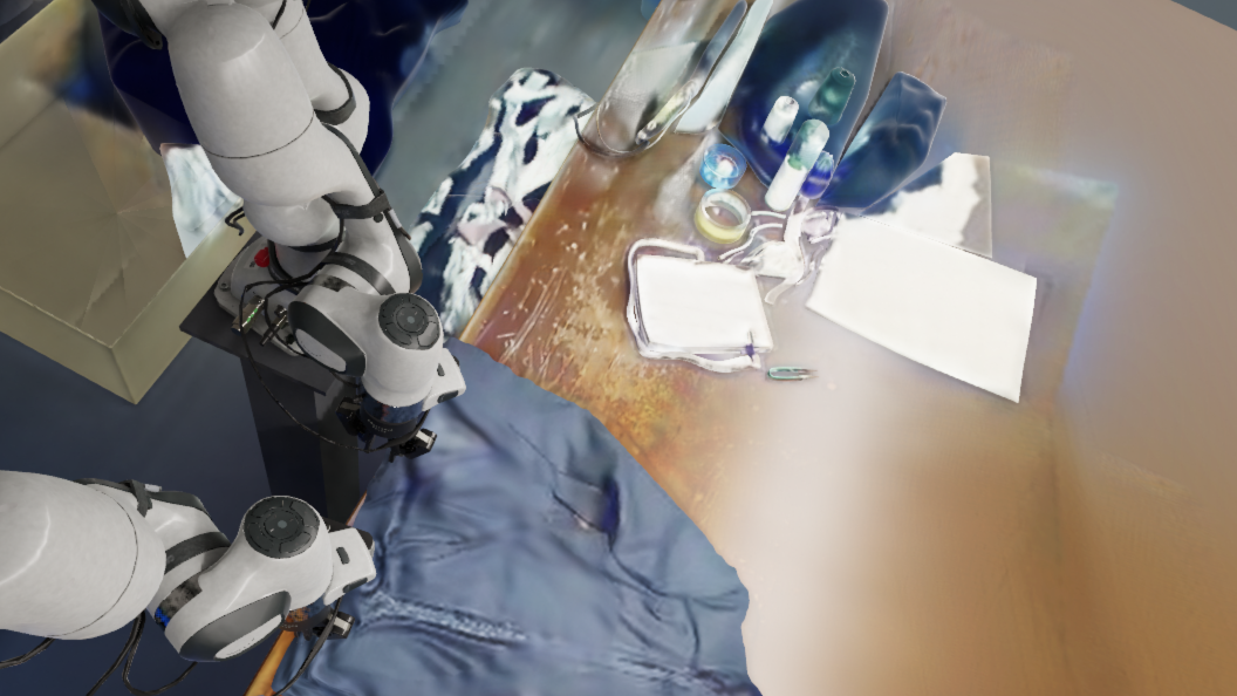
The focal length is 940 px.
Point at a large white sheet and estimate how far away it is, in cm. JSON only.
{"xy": [889, 271], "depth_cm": 176.9}
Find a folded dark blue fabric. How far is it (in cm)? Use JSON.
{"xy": [909, 117], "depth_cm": 190.2}
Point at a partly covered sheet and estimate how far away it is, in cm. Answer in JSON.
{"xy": [963, 204], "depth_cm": 190.2}
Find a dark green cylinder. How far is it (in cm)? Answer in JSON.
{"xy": [835, 89], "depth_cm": 178.5}
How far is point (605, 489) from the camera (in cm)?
141.7
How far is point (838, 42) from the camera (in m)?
1.980
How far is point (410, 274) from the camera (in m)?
1.131
